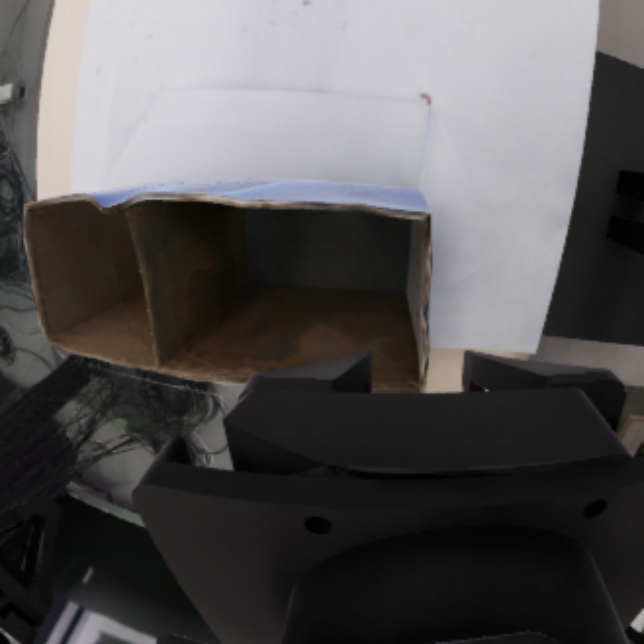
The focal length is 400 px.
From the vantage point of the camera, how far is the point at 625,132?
553mm

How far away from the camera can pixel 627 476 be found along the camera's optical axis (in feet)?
0.143

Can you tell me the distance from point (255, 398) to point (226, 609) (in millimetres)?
46

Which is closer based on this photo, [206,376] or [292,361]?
[206,376]

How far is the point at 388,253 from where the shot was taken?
1.086 feet

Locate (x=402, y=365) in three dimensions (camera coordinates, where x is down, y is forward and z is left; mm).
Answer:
(25, 228, -46)

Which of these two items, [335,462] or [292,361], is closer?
[335,462]

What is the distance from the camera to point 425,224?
0.559 feet

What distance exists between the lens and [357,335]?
26.6cm

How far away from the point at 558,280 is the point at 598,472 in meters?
0.788

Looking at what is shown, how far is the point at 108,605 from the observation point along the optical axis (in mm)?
1141

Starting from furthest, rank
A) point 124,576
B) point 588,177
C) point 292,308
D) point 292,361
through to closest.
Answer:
point 124,576, point 588,177, point 292,308, point 292,361

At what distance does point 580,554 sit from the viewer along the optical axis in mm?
44

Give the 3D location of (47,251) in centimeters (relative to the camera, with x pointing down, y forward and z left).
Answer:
(-4.2, 22.3, 18.4)

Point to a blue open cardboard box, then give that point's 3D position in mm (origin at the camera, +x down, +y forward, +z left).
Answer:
(169, 251), at (-39, 223, 91)

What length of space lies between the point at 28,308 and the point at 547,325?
1.730 m

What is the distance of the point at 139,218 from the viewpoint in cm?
19.6

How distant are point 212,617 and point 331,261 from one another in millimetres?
298
